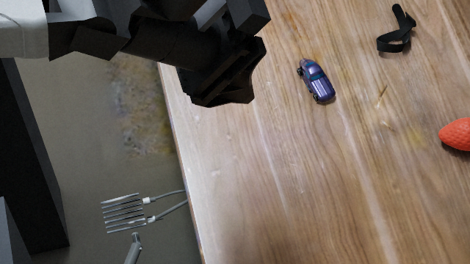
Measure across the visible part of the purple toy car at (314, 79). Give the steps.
True size ≈ 2.9 cm
Opposite edges: (306, 86), (325, 73)
Apparent size = √((325 - 306)² + (86 - 73)²) = 23 px
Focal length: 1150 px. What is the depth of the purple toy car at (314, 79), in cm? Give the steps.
Depth = focal length · true size / apparent size = 1150 · 2.9 / 23 = 145.0 cm
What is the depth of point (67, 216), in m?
2.388
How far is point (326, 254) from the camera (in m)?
1.375
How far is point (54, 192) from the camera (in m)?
2.259
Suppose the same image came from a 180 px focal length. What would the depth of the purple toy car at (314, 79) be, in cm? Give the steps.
Depth = focal length · true size / apparent size = 180 · 2.9 / 23 = 22.7 cm
